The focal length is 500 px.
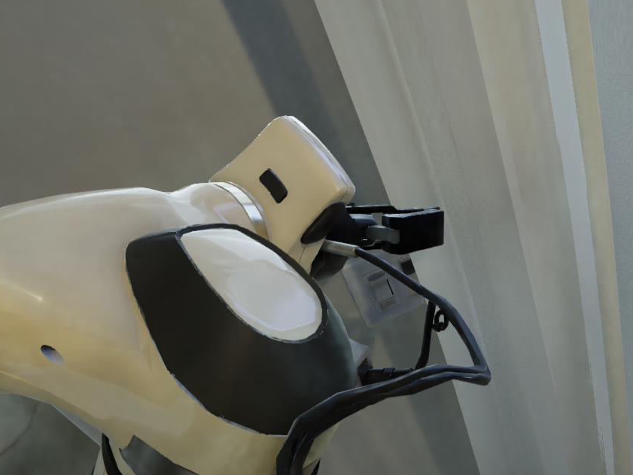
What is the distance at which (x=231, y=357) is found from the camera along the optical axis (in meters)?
0.17

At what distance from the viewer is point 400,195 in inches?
17.47

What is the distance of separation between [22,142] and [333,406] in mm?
446

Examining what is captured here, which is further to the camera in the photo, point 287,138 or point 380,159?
point 380,159

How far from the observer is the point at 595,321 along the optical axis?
0.52 metres

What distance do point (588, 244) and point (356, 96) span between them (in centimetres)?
25.9

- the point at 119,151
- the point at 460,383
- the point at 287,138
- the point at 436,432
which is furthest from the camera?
the point at 436,432

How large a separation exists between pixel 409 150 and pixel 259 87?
16.3 centimetres

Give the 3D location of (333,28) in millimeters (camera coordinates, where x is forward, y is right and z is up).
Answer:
(358, 12, 153)

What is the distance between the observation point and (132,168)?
497mm

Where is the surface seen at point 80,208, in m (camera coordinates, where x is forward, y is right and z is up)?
(0.221, -0.104, 0.013)

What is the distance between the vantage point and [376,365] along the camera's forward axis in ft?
2.35

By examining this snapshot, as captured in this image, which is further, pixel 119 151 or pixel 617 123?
pixel 119 151

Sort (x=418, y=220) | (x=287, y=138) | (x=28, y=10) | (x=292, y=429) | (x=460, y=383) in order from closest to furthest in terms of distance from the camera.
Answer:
(x=292, y=429)
(x=287, y=138)
(x=418, y=220)
(x=28, y=10)
(x=460, y=383)

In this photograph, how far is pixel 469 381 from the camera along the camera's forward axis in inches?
6.64

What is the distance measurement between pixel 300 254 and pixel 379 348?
17.46 inches

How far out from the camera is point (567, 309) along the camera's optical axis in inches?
20.81

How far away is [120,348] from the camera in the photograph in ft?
0.59

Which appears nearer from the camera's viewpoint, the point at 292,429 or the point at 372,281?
the point at 292,429

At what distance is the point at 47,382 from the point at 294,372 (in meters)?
0.09

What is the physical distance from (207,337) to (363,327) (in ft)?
1.69

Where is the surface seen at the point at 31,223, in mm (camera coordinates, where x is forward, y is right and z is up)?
(204, -116, 6)

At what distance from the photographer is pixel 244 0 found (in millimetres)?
437
